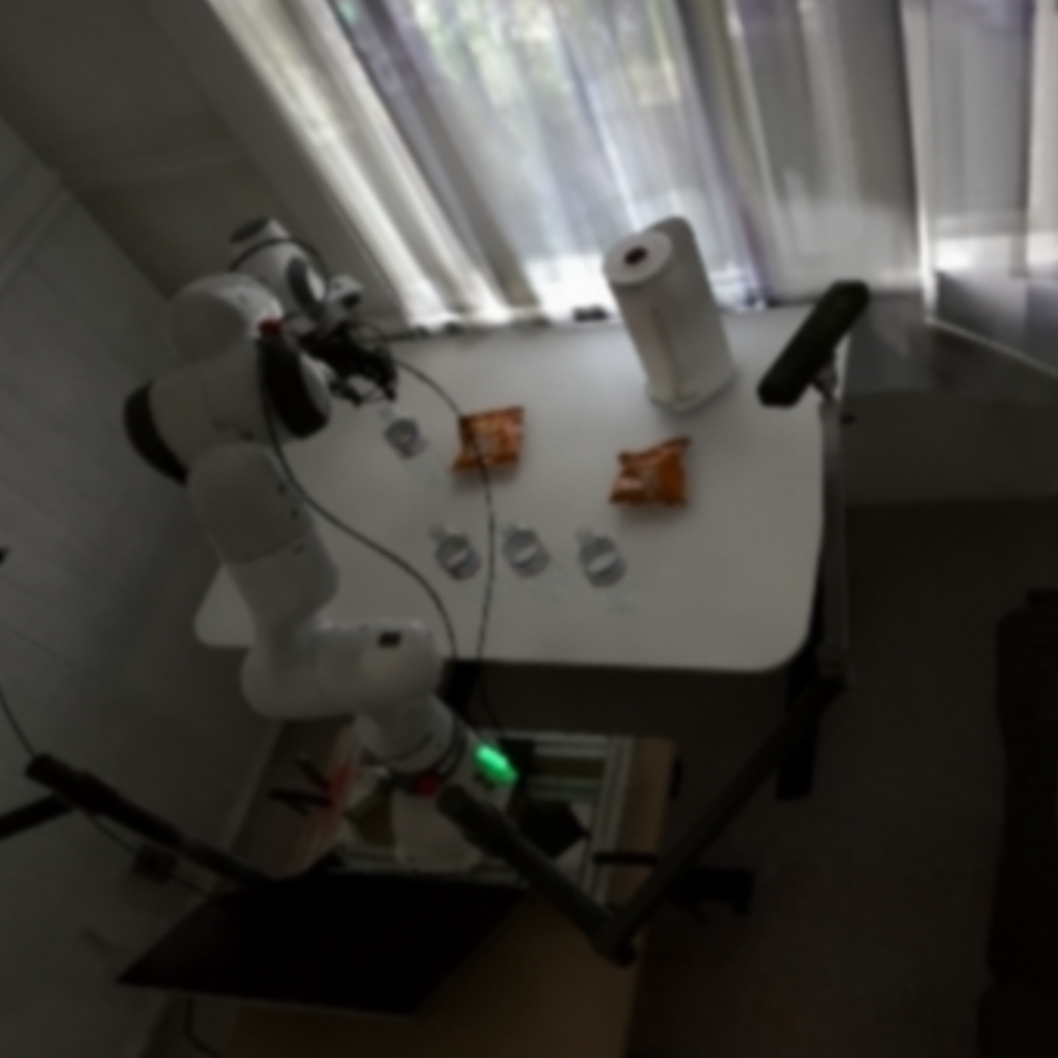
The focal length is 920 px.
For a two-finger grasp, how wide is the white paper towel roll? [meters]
The white paper towel roll measures 0.15m across.
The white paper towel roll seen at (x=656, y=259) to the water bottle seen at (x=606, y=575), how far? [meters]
The distance separating the white paper towel roll seen at (x=656, y=259) and the water bottle seen at (x=606, y=575) is roughly 0.54m.
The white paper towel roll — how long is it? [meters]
The true length of the white paper towel roll, not its pixel size, is 0.30m.
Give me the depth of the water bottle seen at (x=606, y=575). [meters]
In this image, the depth of the water bottle seen at (x=606, y=575) is roughly 1.39m.
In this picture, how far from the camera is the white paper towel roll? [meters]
The estimated depth of the white paper towel roll from the camera is 1.49m.
